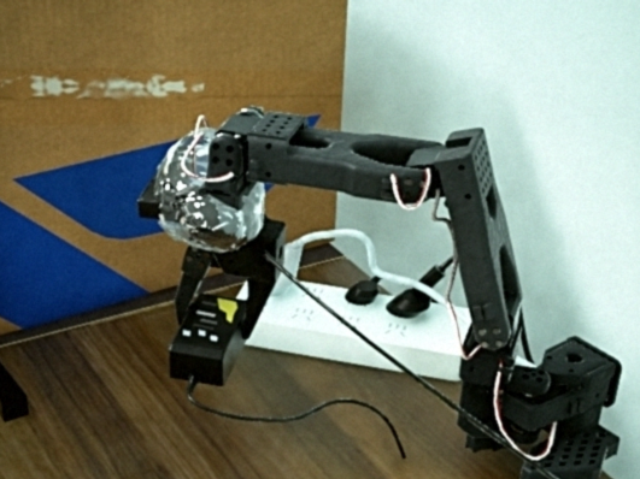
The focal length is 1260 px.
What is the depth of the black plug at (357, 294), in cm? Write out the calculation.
Physical size ≈ 3.1 cm
Opposite edges: (344, 299), (378, 287)
Apparent size = √((378 − 344)² + (299 − 287)²) = 36 px
Distance = focal length × physical size ÷ apparent size = 1260 × 3.1 ÷ 36 = 108.5 cm
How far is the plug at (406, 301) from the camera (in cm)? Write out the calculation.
Physical size ≈ 2.6 cm
Opposite edges: (400, 293), (418, 316)
Apparent size = √((418 − 400)² + (316 − 293)²) = 29 px
Distance = focal length × physical size ÷ apparent size = 1260 × 2.6 ÷ 29 = 113.0 cm
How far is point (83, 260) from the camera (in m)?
1.10
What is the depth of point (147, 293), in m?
1.16
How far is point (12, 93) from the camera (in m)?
0.99
